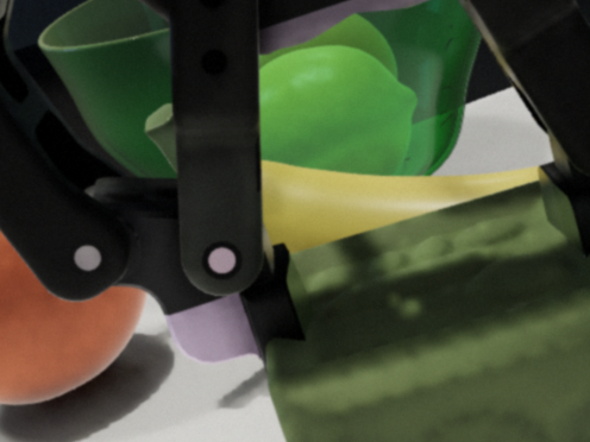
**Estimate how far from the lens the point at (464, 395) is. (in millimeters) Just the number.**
205

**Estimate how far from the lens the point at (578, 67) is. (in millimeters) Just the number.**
202

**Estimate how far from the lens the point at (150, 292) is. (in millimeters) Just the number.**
217

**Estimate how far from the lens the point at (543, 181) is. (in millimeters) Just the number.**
229

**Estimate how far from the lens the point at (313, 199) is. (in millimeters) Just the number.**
356

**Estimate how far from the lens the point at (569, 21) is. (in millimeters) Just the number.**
200

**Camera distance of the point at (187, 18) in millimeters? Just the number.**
195

